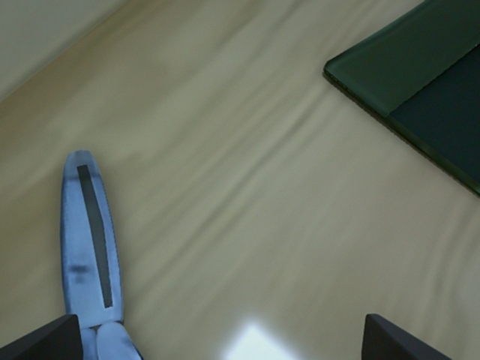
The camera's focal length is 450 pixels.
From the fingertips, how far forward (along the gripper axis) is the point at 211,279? 5.5 centimeters.
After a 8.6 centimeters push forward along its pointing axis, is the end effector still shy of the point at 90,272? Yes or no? No.
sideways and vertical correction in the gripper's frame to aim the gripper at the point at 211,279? 0.6 centimeters left, 2.0 centimeters down.
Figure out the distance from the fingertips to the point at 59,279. 8.6 centimeters.
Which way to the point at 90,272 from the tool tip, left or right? Left.
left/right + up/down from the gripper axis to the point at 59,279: 6.4 centimeters left, 1.9 centimeters down.
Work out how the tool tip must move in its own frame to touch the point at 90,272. 5.0 centimeters left, 1.3 centimeters down, 4.9 centimeters forward.
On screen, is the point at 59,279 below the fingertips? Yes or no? No.
